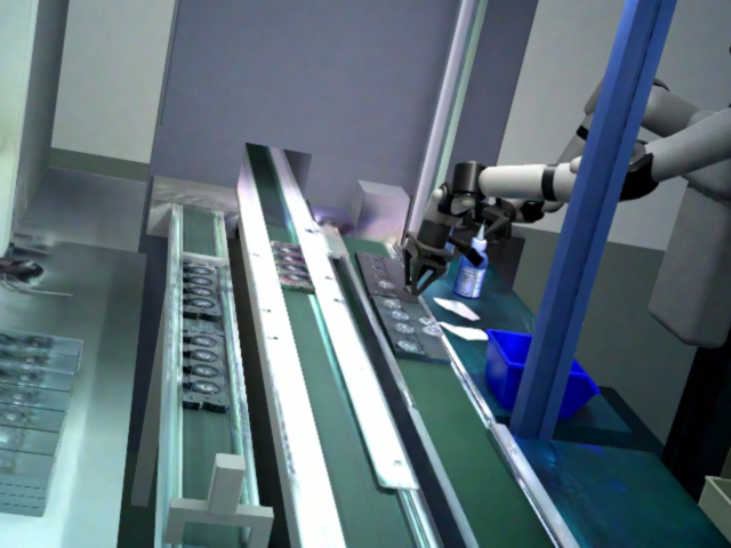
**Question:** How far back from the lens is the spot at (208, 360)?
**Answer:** 5 ft

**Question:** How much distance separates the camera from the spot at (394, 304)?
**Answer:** 6 ft

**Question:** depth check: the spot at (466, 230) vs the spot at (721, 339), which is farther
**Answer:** The spot at (466, 230)

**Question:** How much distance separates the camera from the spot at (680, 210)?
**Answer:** 7 ft

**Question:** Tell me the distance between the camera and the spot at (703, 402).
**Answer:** 7 ft

